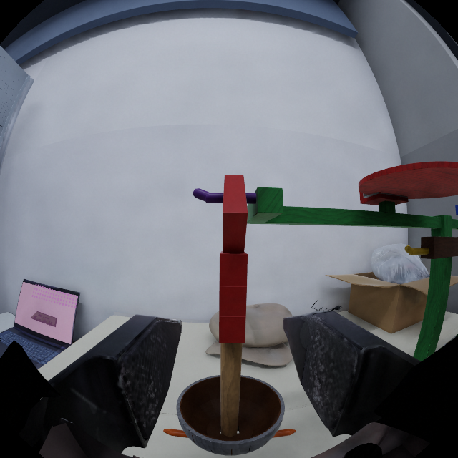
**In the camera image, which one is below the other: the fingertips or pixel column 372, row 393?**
Pixel column 372, row 393 appears below the fingertips in the camera image.

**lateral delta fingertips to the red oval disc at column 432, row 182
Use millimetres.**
My estimate is 154 mm to the right.

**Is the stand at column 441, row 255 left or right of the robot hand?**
It's right for the stand at column 441, row 255.

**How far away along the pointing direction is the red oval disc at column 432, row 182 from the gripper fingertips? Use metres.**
0.013 m along the approach axis.

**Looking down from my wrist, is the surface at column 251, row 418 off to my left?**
no

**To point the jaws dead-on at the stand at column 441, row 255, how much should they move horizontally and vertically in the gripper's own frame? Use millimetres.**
Move the gripper 195 mm to the right and 18 mm up.

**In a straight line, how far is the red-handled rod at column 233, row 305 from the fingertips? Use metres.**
Distance is 0.020 m.

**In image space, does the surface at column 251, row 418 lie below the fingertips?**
Yes.

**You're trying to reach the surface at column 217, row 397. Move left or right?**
The answer is left.

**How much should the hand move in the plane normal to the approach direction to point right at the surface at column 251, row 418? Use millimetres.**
In gripper coordinates, pointing the fingers straight at the surface at column 251, row 418 calls for a shift of 16 mm to the right and 112 mm down.

